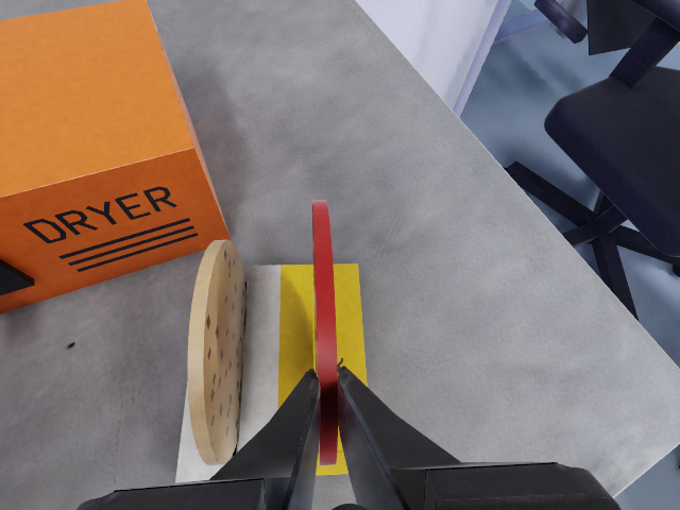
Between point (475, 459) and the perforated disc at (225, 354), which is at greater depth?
point (475, 459)

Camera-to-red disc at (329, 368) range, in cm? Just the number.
12.0

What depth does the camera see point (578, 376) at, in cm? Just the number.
27.3

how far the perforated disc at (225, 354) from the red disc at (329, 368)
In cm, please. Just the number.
9.0

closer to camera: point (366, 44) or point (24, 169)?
point (24, 169)

